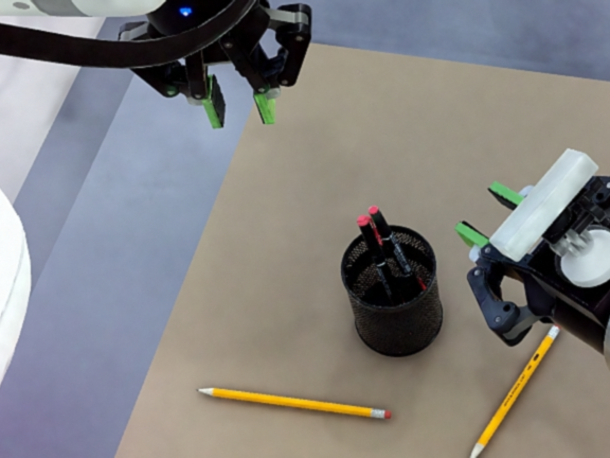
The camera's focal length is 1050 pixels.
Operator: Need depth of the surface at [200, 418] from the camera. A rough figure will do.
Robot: 0.97 m
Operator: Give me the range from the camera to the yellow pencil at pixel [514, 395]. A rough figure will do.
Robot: 0.92 m
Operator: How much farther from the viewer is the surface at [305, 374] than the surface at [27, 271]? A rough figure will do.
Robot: 0.59 m
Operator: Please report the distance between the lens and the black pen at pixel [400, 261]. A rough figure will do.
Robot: 0.93 m
